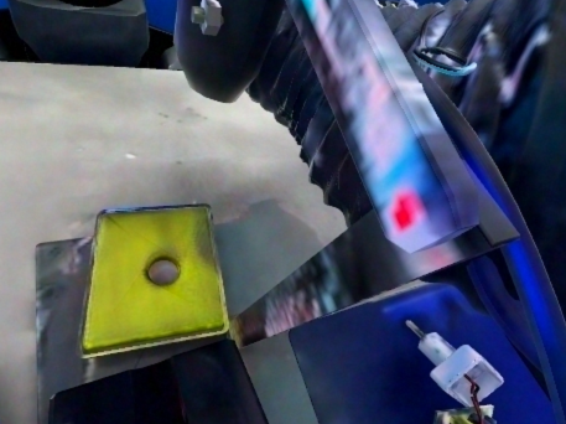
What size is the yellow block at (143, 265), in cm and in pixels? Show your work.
Actual span ~ 7.1 cm
Opposite edges: (136, 210), (154, 339)
Apparent span = sqrt((154 - 136)**2 + (339 - 210)**2) = 130 px
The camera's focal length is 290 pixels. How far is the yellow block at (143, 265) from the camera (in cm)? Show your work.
Depth = focal length * actual span / apparent span = 290 * 7.1 / 130 = 15.8 cm
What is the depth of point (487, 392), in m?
0.175
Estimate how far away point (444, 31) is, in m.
0.082
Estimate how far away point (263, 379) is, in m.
0.172
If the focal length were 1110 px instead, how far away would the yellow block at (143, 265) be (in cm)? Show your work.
Depth = focal length * actual span / apparent span = 1110 * 7.1 / 130 = 60.6 cm
